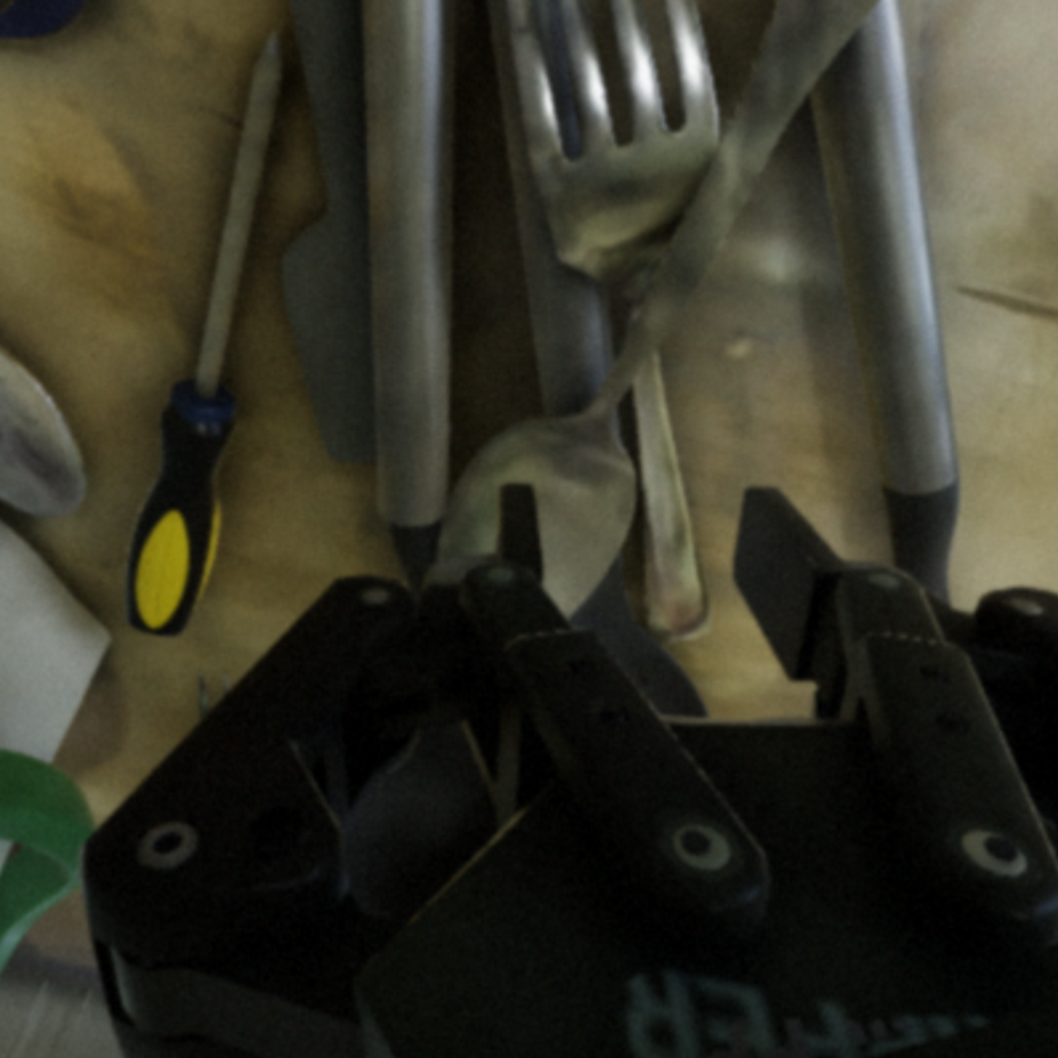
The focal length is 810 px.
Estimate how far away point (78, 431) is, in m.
0.268
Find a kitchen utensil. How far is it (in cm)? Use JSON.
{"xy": [418, 376], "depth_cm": 21.0}
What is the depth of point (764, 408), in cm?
24.5
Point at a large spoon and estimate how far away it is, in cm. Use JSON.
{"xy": [859, 131], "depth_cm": 17.9}
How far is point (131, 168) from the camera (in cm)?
21.9
